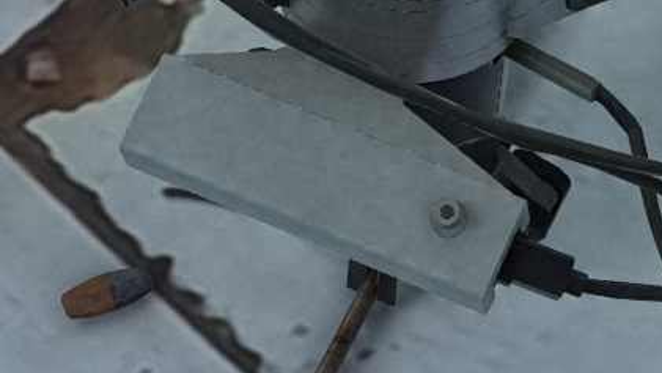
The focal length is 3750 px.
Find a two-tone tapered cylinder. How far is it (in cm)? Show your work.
Pixel: (128, 285)
Endpoints: (63, 307), (150, 278)
Size in pixels = √((150 − 63)² + (307 − 278)²) = 92 px
Real size ≈ 3.4 cm
Distance from the camera = focal length × real size / size in pixels = 3750 × 3.4 / 92 = 138.6 cm
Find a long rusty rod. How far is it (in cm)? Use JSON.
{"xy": [332, 365], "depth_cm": 137.7}
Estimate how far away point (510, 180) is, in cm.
131.6
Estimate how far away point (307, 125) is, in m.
1.218
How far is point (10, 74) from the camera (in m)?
1.450
